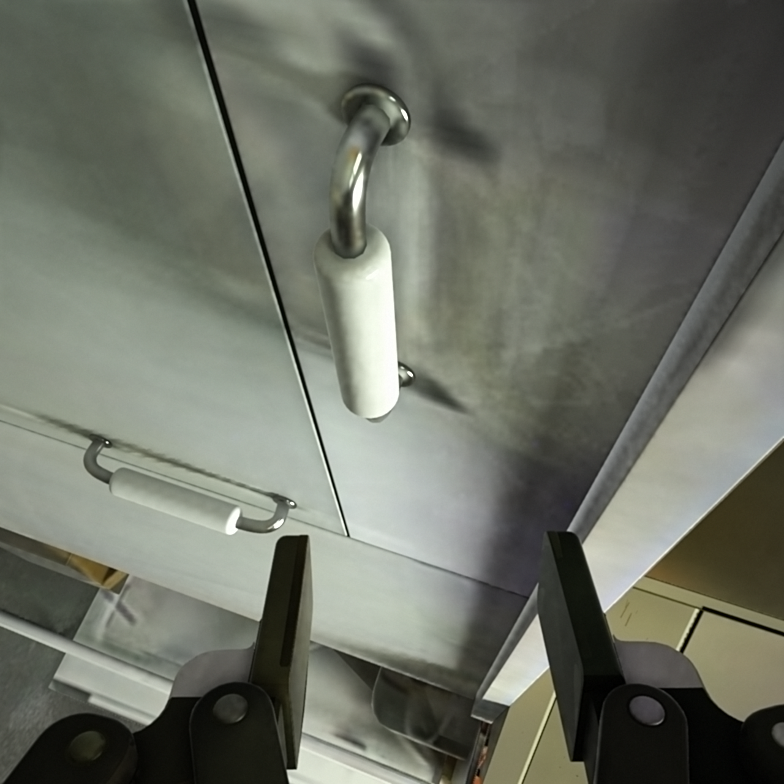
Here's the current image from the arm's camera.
From where the picture was taken, the spot at x=410, y=179 is about 18.4 centimetres away.
Getting the TCP in line with the spot at x=277, y=47 takes 3.1 centimetres to the left and 9.2 centimetres up.
Measured sideways from the fingers, the position of the spot at x=89, y=310 is 13.4 centimetres to the left.
